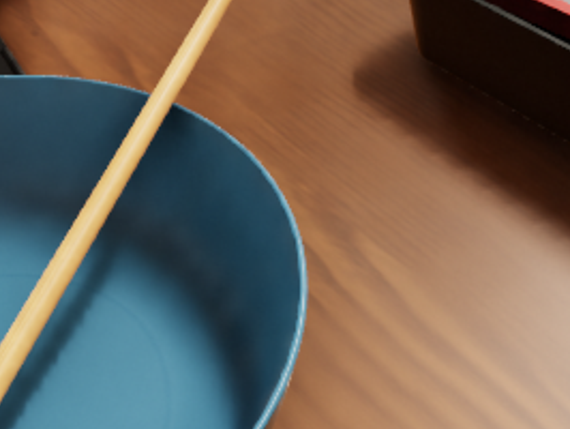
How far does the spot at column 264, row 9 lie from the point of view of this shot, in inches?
20.3
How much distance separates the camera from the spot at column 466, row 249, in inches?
16.0
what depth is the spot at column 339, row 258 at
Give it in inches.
16.0
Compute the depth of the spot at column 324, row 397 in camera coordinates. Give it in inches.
14.4
